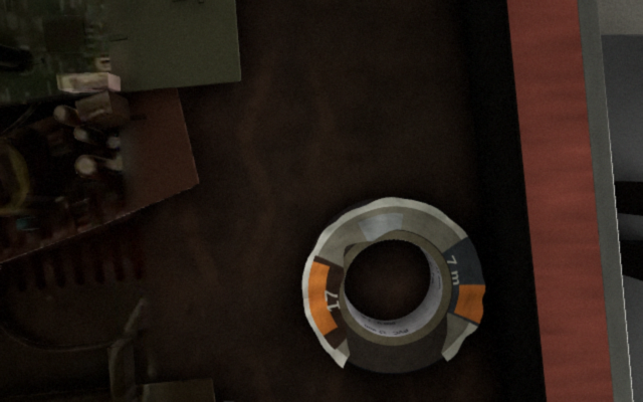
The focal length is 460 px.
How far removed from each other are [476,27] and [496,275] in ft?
0.289

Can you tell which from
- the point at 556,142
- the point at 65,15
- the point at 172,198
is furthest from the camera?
the point at 556,142

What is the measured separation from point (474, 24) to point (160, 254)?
0.141m

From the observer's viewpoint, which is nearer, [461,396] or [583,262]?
[461,396]

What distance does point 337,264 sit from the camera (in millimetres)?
156

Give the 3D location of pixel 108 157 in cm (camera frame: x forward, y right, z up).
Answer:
(15.5, -7.2, 1.5)

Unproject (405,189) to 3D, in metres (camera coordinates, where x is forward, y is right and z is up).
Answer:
(0.173, 0.032, 0.004)

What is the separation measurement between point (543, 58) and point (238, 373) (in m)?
0.182

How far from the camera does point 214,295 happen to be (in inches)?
6.92

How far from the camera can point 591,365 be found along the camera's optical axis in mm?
205

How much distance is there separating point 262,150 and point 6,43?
0.091 meters

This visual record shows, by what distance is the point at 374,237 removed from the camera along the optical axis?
0.155m

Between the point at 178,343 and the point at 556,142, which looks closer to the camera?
the point at 178,343

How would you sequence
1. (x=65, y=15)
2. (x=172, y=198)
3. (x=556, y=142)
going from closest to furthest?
(x=65, y=15)
(x=172, y=198)
(x=556, y=142)

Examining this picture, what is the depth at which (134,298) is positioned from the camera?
0.576ft

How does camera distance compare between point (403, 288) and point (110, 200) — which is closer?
point (110, 200)

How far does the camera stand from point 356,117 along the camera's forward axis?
0.171 meters

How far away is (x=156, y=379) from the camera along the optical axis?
0.178m

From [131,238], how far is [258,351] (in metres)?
0.065

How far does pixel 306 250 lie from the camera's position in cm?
17.5

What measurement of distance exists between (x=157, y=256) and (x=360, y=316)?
80 mm

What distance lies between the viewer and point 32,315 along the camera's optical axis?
0.176 m

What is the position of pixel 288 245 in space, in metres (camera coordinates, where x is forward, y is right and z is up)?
(0.175, -0.012, -0.017)
